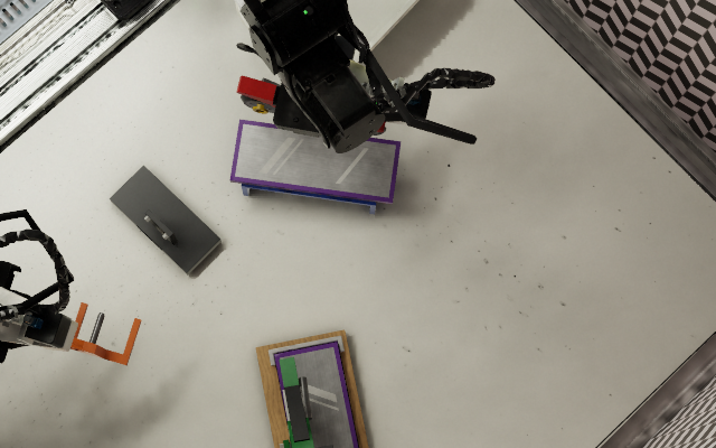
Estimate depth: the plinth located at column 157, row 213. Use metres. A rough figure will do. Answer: 1.7 meters
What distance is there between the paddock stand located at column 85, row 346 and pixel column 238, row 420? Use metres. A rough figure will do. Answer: 0.2 meters
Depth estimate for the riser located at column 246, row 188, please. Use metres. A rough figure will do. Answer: 1.7 meters
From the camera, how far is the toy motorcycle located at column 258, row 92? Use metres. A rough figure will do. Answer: 1.6 meters
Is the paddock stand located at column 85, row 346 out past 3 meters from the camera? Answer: no
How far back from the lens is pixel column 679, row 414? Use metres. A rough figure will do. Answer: 1.6 meters
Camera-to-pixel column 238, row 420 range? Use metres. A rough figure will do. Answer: 1.6 meters
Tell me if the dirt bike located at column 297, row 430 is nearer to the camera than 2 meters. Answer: yes
